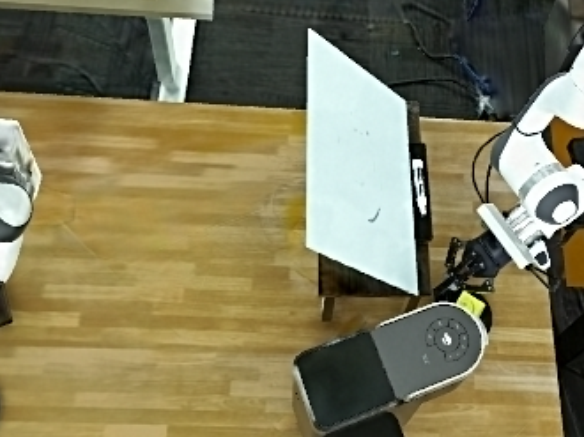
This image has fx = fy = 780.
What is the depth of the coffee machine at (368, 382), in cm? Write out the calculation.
Actual size ≈ 34.3 cm
Edge pixels: (293, 411), (488, 337)
Size in the image = √((488 − 293)² + (411 − 337)²) = 209 px
Depth = focal length × actual size ÷ size in the image = 780 × 34.3 ÷ 209 = 128.0 cm
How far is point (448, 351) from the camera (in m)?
1.198
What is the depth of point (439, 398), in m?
1.463
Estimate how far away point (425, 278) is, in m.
1.371
